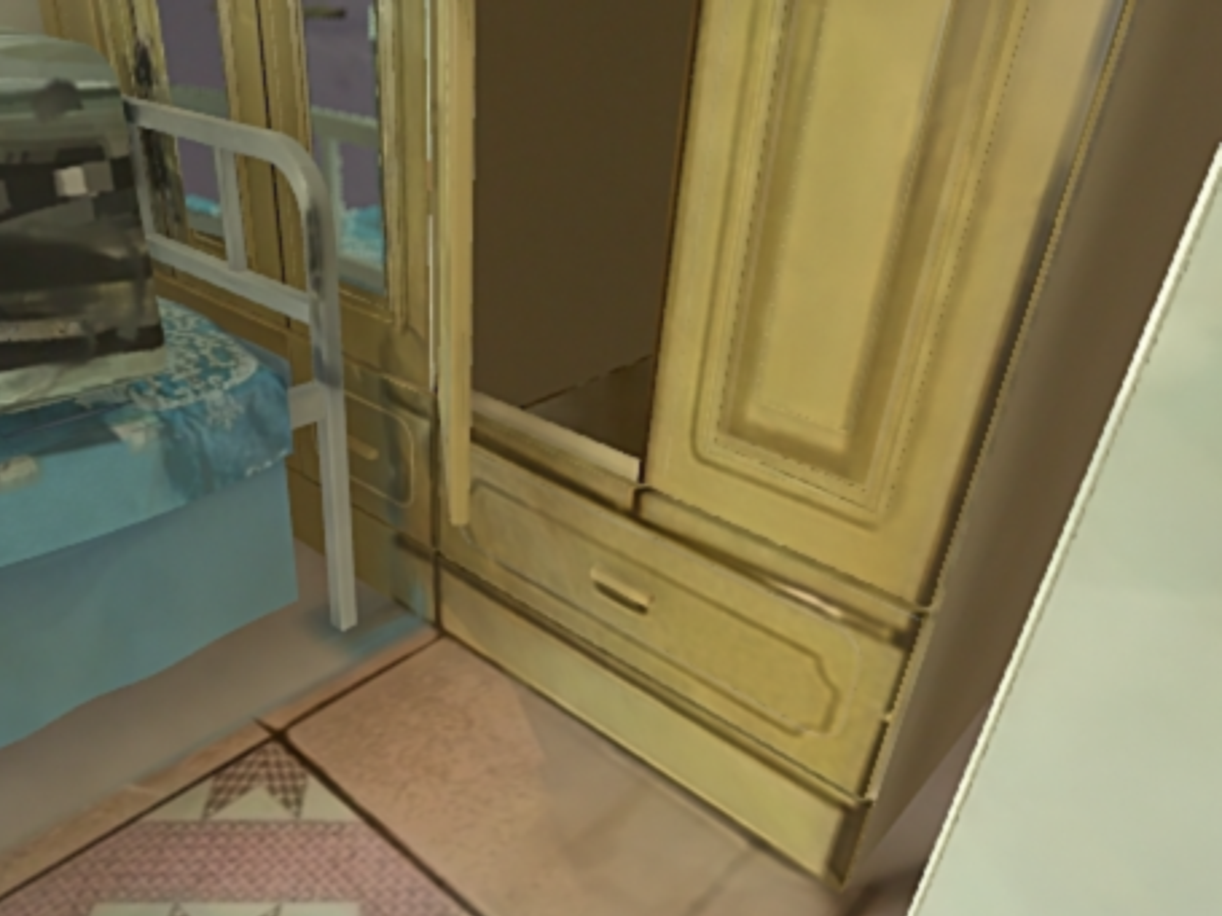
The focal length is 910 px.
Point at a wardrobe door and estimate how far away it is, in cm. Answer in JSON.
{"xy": [898, 347], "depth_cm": 69.8}
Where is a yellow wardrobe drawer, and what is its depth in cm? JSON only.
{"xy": [742, 662], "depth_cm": 91.8}
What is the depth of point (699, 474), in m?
0.871
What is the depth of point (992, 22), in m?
0.581
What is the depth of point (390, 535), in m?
1.283
